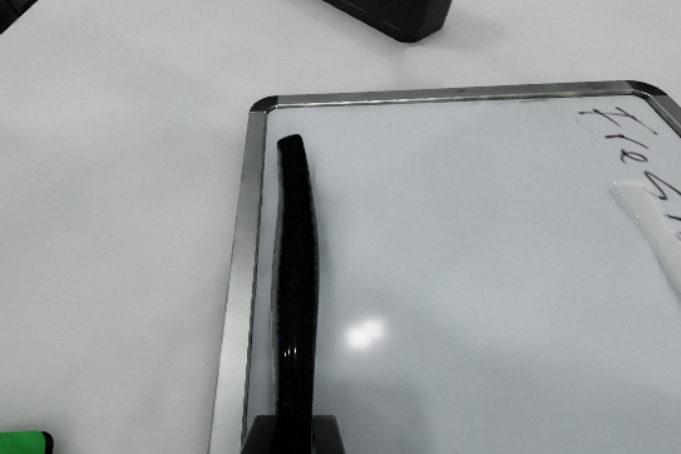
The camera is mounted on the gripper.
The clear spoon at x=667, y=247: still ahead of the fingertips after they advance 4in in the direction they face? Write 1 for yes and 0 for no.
0
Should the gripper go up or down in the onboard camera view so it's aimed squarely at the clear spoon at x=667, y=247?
Up, toward the clear spoon at x=667, y=247.
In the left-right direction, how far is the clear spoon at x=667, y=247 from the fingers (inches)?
6.9in to the right, more or less.
